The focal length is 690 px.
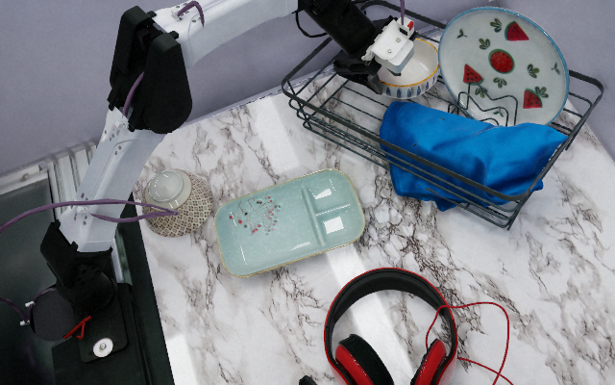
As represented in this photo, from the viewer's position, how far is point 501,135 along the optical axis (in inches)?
35.66

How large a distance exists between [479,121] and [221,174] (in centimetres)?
41.7

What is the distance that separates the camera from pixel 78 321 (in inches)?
40.05

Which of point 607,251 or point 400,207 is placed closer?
point 607,251

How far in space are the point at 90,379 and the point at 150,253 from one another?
0.668 ft

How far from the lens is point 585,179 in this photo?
101.4cm

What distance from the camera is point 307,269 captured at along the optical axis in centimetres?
101.4

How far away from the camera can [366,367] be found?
838 mm

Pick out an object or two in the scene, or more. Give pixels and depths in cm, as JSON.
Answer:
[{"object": "dark wire dish rack", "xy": [597, 83], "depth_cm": 96.7}, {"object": "light green divided plate", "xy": [296, 231], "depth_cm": 103.7}, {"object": "red headphones", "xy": [351, 361], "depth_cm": 84.5}]

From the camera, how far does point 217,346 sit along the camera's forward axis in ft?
3.201

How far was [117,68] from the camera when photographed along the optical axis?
0.847 m

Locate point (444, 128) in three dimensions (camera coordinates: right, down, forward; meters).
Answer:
(0.192, -0.090, 0.969)

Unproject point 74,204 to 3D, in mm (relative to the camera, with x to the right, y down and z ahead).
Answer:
(-256, 13, 759)

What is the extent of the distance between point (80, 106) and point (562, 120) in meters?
0.767

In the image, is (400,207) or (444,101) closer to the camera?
(400,207)

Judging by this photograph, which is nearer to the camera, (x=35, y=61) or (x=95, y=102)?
(x=35, y=61)

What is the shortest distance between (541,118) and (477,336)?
13.16 inches

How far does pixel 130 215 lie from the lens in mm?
1128
